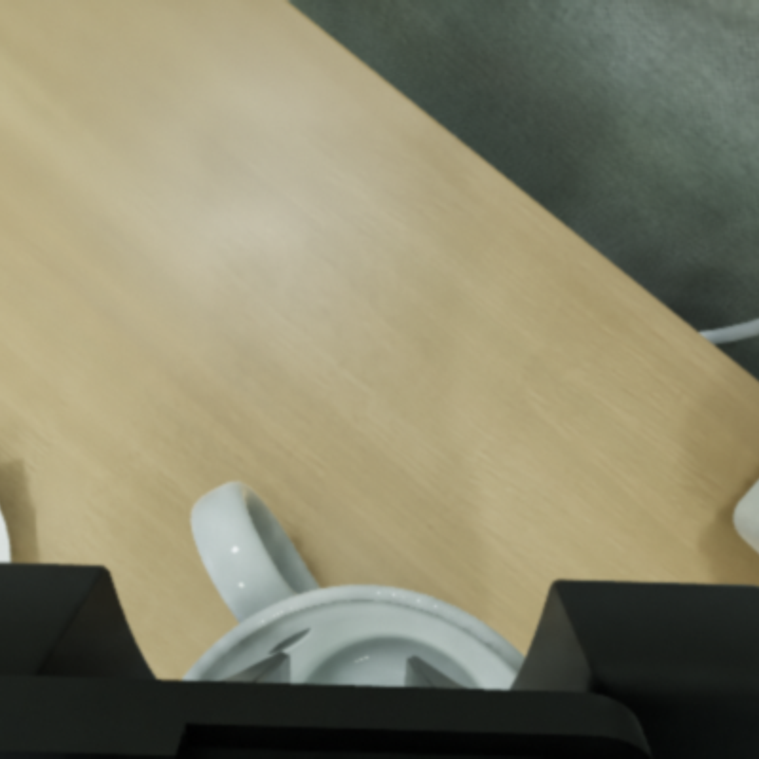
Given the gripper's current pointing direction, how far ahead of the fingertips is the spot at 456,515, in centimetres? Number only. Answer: 8.7
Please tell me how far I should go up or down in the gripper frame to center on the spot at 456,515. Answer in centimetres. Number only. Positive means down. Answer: 2.2
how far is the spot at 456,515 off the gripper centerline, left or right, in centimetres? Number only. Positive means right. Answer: 3.7
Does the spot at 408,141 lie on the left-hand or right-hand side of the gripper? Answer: right
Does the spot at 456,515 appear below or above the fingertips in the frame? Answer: above
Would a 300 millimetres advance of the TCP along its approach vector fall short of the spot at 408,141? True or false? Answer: false
